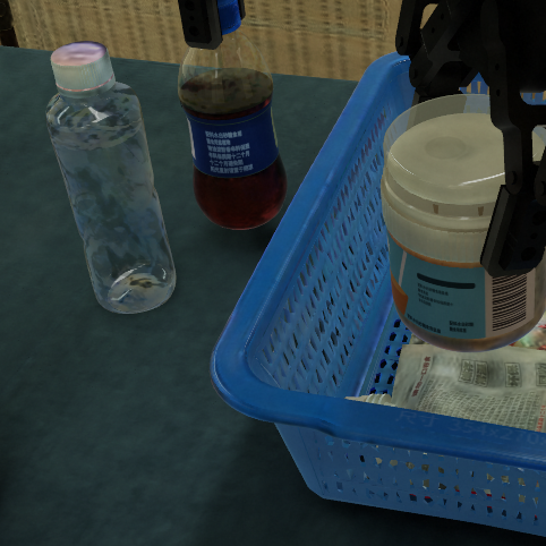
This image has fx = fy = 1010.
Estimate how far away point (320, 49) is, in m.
1.52
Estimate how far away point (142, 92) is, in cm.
89.1
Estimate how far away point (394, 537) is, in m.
0.52
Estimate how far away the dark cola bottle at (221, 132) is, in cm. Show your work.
True size ≈ 5.4 cm
Endpoints: (190, 137), (273, 124)
Size in pixels = √((273 - 190)² + (137 - 124)²) = 84 px
Depth = focal length · true size / size in pixels = 1010 · 5.4 / 84 = 64.9 cm
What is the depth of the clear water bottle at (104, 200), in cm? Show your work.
True size ≈ 5.1 cm
Endpoints: (72, 208), (156, 190)
Size in pixels = √((156 - 72)² + (208 - 190)²) = 86 px
Depth = focal length · true size / size in pixels = 1010 · 5.1 / 86 = 59.9 cm
